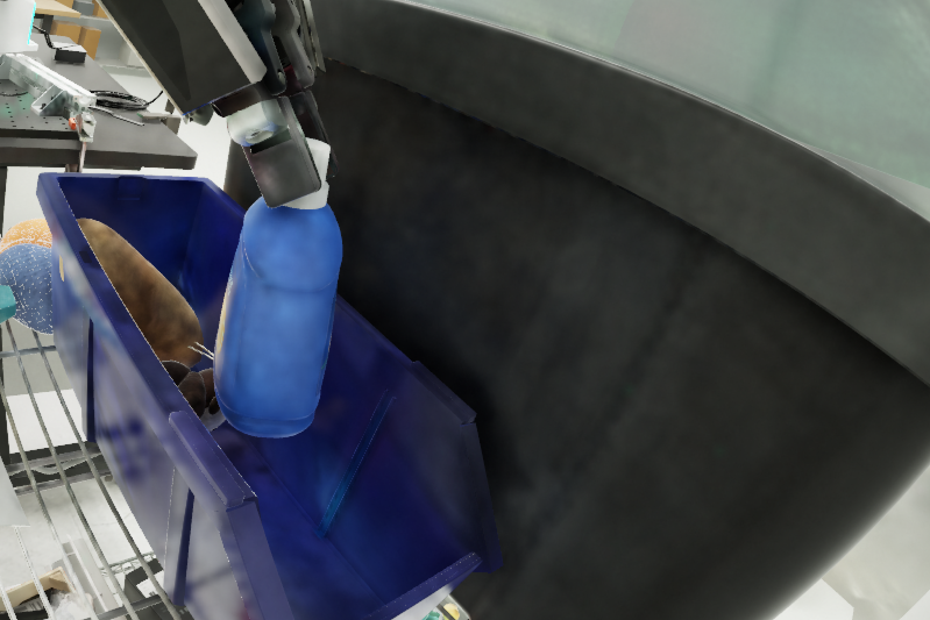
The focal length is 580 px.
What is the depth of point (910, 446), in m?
0.140
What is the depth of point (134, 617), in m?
0.241
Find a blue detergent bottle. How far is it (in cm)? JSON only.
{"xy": [261, 354], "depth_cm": 21.8}
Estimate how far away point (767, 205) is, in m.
0.144
